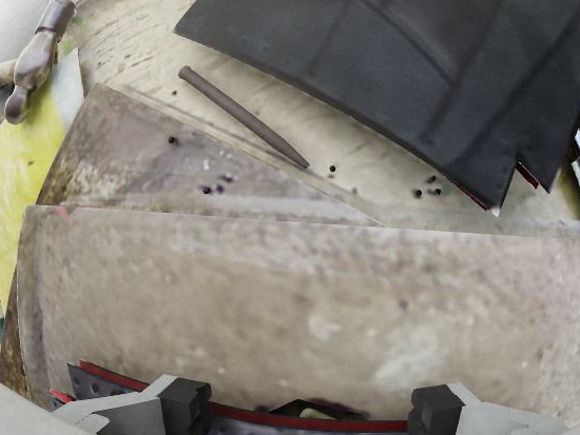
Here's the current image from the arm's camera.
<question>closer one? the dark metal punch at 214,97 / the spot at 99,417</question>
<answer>Comparing the dark metal punch at 214,97 with the spot at 99,417, the nearer to the camera is the spot at 99,417.</answer>
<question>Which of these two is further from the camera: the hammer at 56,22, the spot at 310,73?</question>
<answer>Between the hammer at 56,22 and the spot at 310,73, the one lying at greater depth is the hammer at 56,22.</answer>
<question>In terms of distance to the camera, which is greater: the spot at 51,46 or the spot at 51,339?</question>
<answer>Of the spot at 51,46 and the spot at 51,339, the camera is farther from the spot at 51,46.</answer>
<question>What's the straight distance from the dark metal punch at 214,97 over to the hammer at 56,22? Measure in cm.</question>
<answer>As the crow flies, the dark metal punch at 214,97 to the hammer at 56,22 is 14.5 centimeters.</answer>
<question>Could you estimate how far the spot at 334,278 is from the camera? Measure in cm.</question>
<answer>The depth at the spot at 334,278 is 9.8 centimeters.</answer>
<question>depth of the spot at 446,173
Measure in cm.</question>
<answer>Looking through the camera, the spot at 446,173 is about 10.4 centimeters away.</answer>
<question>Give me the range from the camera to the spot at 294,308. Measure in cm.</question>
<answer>The depth at the spot at 294,308 is 9.8 centimeters.</answer>
